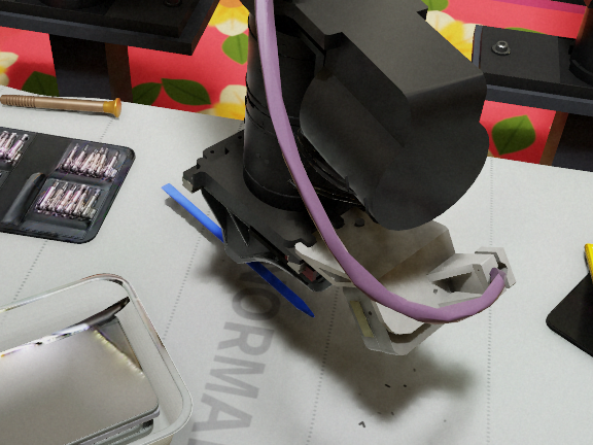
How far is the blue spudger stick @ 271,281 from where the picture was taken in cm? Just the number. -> 52.6
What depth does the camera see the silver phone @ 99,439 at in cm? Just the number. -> 43.9
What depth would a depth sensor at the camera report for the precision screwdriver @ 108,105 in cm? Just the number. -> 65.3
